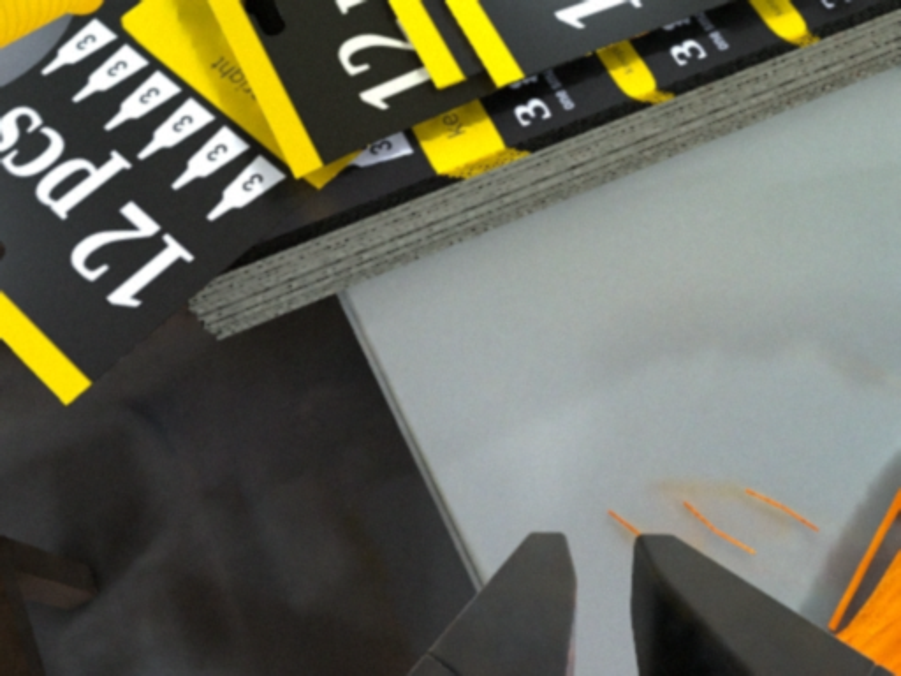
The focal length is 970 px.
**Tell me the horizontal and vertical moves to align the end effector with the spot at [775, 250]. [cm]**
right: 7.3 centimeters; up: 0.0 centimeters

**how far from the spot at [695, 310] are the gripper tips right now
[cm]**
18.4 centimeters

**pointing line of jaws within 3.1 centimeters of the spot at [586, 477]
Reply YES or NO.**
NO

